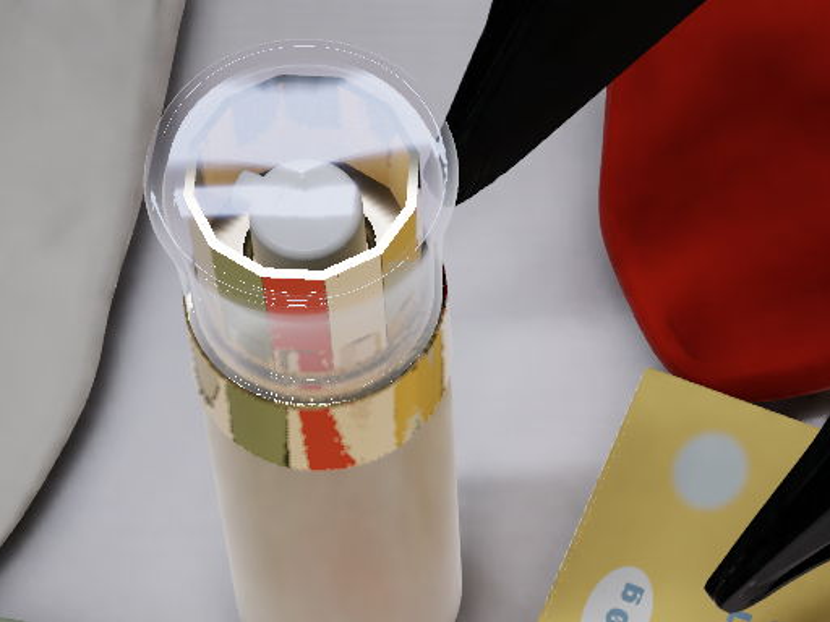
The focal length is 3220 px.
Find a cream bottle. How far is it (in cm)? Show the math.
Location: (289, 481)
Endpoints: (219, 499), (455, 471)
Apparent size = √((455 - 219)² + (499 - 471)²) = 238 px
Real size ≈ 4.1 cm
Distance = focal length · real size / apparent size = 3220 · 4.1 / 238 = 55.5 cm
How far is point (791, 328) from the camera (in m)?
0.626
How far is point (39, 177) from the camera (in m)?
0.636
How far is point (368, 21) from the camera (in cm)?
67.3
